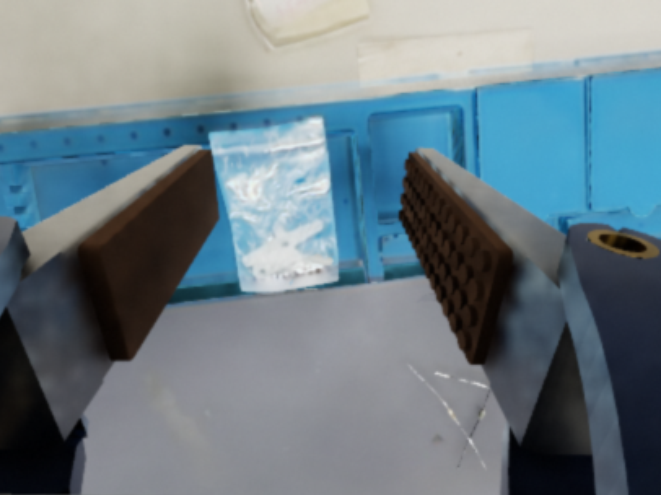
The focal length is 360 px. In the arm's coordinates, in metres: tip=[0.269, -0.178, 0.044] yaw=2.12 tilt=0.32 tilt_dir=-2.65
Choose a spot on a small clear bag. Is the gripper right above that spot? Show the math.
Small clear bag: at (280, 186)
Spot straight below the gripper: (309, 182)
Offset right in the image ≈ -0.010 m
Offset up in the image ≈ -0.002 m
Image right, in the arm's axes = (cos(yaw), sin(yaw)) = (cos(2.12), sin(2.12)) = (-0.522, 0.853)
Image up, in the arm's axes = (-sin(yaw), cos(yaw)) = (-0.853, -0.522)
Move = offset right × image right + offset up × image up = -0.010 × (-0.522, 0.853) + (-0.002) × (-0.853, -0.522) = (0.007, -0.007) m
Target = tip + move = (0.269, -0.178) + (0.007, -0.007) = (0.276, -0.185) m
Distance to move = √(0.007² + (-0.007)²) = 0.010 m
Lined up (within 0.02 m)? 0.010 < 0.02, so yes
